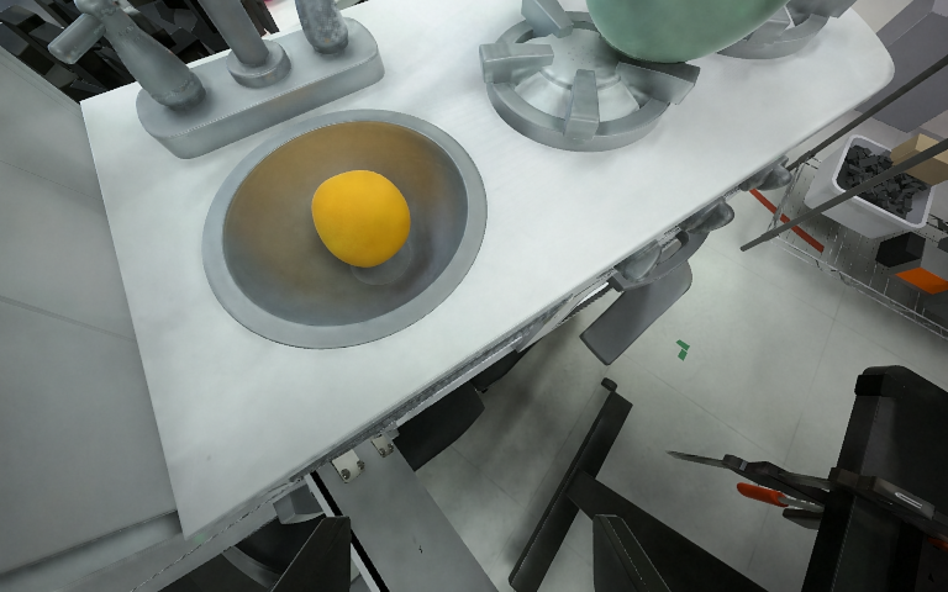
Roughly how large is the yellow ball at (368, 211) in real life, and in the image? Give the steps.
Physical size ≈ 6.1 cm
Endpoints: (323, 242), (399, 191)
Size in the image = sqrt((399 - 323)^2 + (242 - 191)^2) = 92 px
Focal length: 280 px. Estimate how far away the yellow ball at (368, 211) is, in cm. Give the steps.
Depth = focal length * physical size / size in the image = 280 * 6.1 / 92 = 18.6 cm
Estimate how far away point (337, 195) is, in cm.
17.3
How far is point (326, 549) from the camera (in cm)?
6.2
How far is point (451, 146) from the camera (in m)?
0.186
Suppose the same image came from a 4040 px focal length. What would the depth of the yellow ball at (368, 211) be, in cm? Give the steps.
Depth = focal length * physical size / size in the image = 4040 * 6.1 / 92 = 267.9 cm
